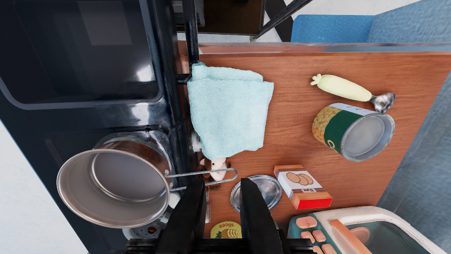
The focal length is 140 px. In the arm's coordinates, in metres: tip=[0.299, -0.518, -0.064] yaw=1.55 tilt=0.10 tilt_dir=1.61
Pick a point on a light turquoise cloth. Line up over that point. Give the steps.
Light turquoise cloth: at (227, 114)
Going straight down, the gripper lands at: (221, 169)
Error right in the image ≈ 0.011 m
Error up in the image ≈ 0.038 m
Image right, in the arm's axes = (cos(yaw), sin(yaw)) = (cos(1.55), sin(1.55)) = (0.021, 1.000)
Image up, in the arm's axes = (-sin(yaw), cos(yaw)) = (-1.000, 0.021)
Move = error right · image right + error up · image up = 0.011 · (0.021, 1.000) + 0.038 · (-1.000, 0.021) = (-0.038, 0.012) m
Target = tip + move = (0.299, -0.518) + (-0.038, 0.012) = (0.261, -0.506) m
Length of the move = √((-0.038)² + 0.012²) = 0.040 m
Lined up before moving (within 0.02 m)? 0.040 ≥ 0.02, so no
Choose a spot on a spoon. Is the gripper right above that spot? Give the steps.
Spoon: at (381, 102)
Going straight down, the gripper lands at: (221, 169)
Error right in the image ≈ 0.237 m
Error up in the image ≈ 0.048 m
Image right, in the arm's axes = (cos(yaw), sin(yaw)) = (cos(1.55), sin(1.55)) = (0.021, 1.000)
Image up, in the arm's axes = (-sin(yaw), cos(yaw)) = (-1.000, 0.021)
Move = error right · image right + error up · image up = 0.237 · (0.021, 1.000) + 0.048 · (-1.000, 0.021) = (-0.043, 0.238) m
Target = tip + move = (0.299, -0.518) + (-0.043, 0.238) = (0.256, -0.280) m
Length of the move = √((-0.043)² + 0.238²) = 0.242 m
Lined up (within 0.02 m)? 0.242 ≥ 0.02, so no
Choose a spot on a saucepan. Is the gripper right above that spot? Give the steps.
Saucepan: at (108, 171)
Going straight down, the gripper lands at: (221, 169)
Error right in the image ≈ -0.125 m
Error up in the image ≈ -0.015 m
Image right, in the arm's axes = (cos(yaw), sin(yaw)) = (cos(1.55), sin(1.55)) = (0.021, 1.000)
Image up, in the arm's axes = (-sin(yaw), cos(yaw)) = (-1.000, 0.021)
Move = error right · image right + error up · image up = -0.125 · (0.021, 1.000) + (-0.015) · (-1.000, 0.021) = (0.012, -0.125) m
Target = tip + move = (0.299, -0.518) + (0.012, -0.125) = (0.311, -0.643) m
Length of the move = √(0.012² + (-0.125)²) = 0.126 m
Lined up (within 0.02 m)? 0.126 ≥ 0.02, so no
